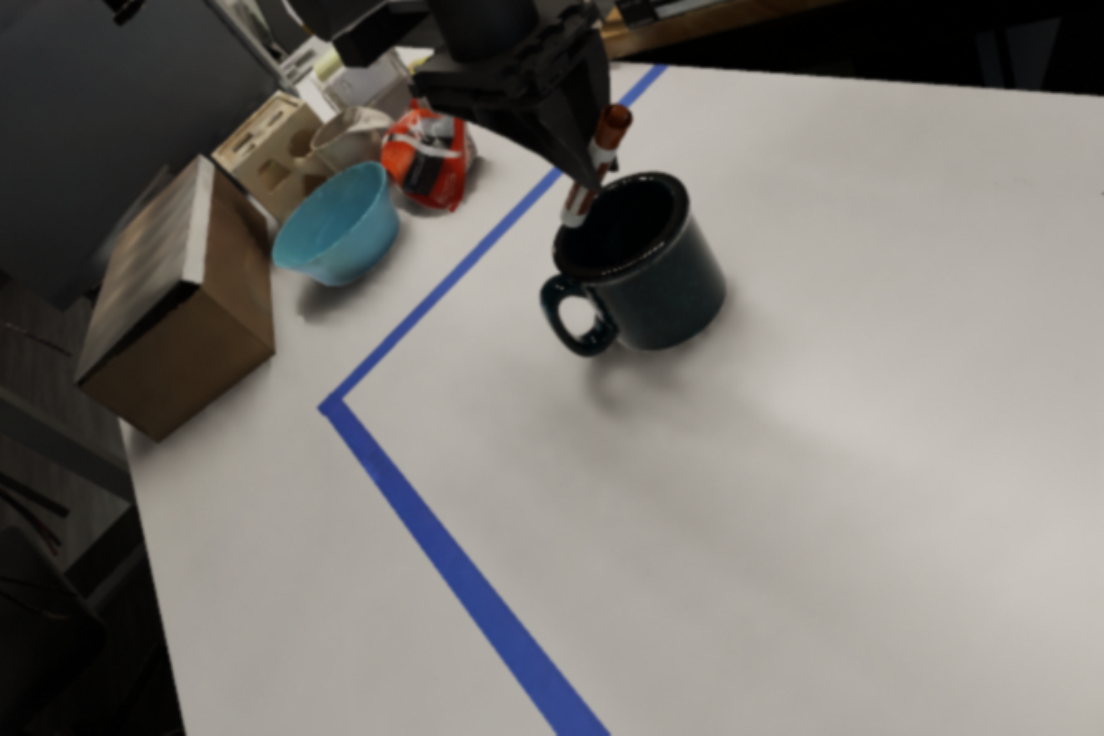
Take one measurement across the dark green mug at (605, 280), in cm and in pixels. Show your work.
Actual size ≈ 12.5 cm
Opposite edges: (542, 309), (705, 236)
Apparent size = √((705 − 542)² + (309 − 236)²) = 179 px
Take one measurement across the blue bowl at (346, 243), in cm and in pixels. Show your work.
Actual size ≈ 14.6 cm
Opposite edges: (300, 272), (388, 184)
Apparent size = √((388 − 300)² + (272 − 184)²) = 124 px
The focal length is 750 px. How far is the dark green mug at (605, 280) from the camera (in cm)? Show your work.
Distance from the camera = focal length × actual size ÷ apparent size = 750 × 12.5 ÷ 179 = 52.4 cm
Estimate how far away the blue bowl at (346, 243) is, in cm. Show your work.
Distance from the camera = focal length × actual size ÷ apparent size = 750 × 14.6 ÷ 124 = 88.3 cm
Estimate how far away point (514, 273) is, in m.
0.733
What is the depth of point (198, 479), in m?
0.833
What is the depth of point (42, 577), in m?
1.390
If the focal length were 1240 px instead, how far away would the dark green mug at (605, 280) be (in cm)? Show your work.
Distance from the camera = focal length × actual size ÷ apparent size = 1240 × 12.5 ÷ 179 = 86.6 cm
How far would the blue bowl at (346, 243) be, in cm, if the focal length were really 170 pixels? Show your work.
Distance from the camera = focal length × actual size ÷ apparent size = 170 × 14.6 ÷ 124 = 20.0 cm
